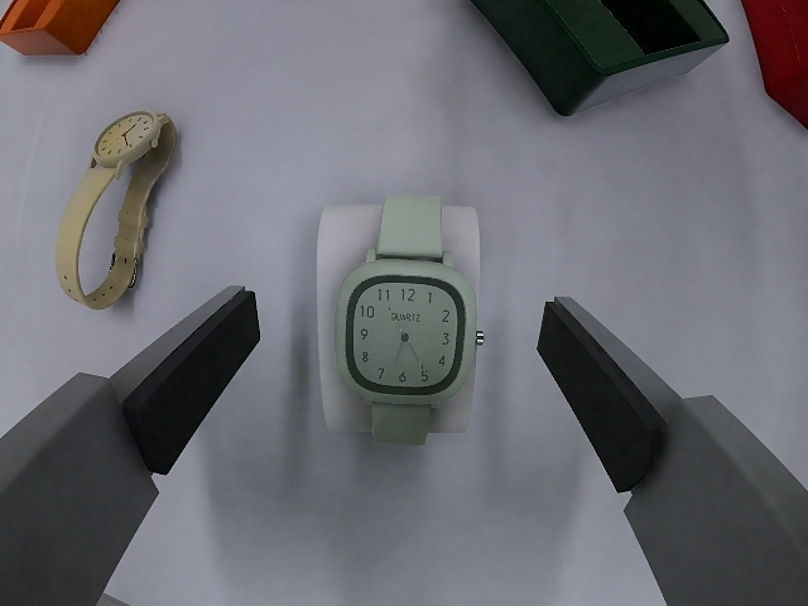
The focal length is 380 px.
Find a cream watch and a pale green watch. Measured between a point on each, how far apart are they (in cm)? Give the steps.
Cream watch: at (154, 131), depth ≈ 11.5 cm
Pale green watch: at (421, 307), depth ≈ 8.8 cm
Gap in the image plane ≈ 12.2 cm
Depth gap = 11.5 - 8.8 = 2.7 cm
Straight-line distance = √(gap in the image plane² + depth gap²) = √(12.2² + 2.7²) = 12.5 cm
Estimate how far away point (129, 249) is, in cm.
13.2
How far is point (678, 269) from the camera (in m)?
0.141
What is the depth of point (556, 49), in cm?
11.0
